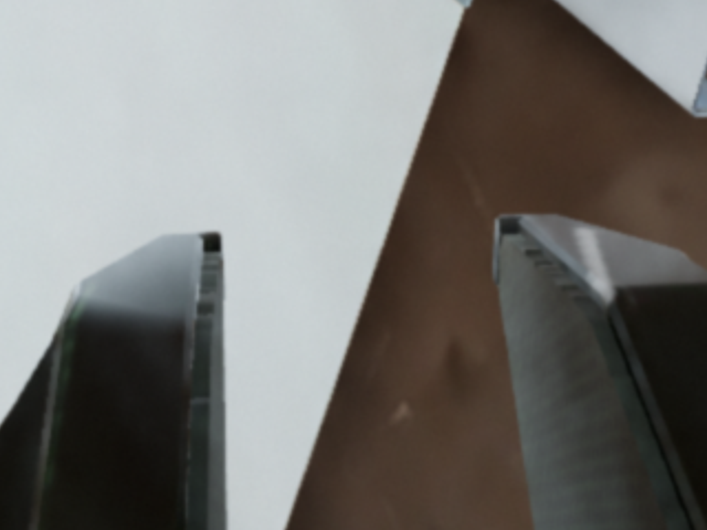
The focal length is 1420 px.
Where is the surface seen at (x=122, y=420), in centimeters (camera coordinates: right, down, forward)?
(-1.2, 0.8, 7.1)

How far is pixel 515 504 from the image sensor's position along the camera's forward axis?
0.744 feet

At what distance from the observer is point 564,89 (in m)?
0.211

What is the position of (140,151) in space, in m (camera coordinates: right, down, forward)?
(-0.031, -0.016, 0.204)

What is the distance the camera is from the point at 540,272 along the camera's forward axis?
9.2cm

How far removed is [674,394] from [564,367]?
15mm

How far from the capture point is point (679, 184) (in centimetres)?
19.7

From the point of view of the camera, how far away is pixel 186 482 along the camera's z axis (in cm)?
6.7

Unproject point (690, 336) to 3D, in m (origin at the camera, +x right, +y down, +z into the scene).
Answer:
(0.018, 0.004, 0.076)

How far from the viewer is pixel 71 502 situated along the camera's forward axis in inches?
2.58

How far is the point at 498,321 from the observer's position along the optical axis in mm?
226

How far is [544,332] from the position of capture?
92 millimetres

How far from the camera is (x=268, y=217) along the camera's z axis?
178mm
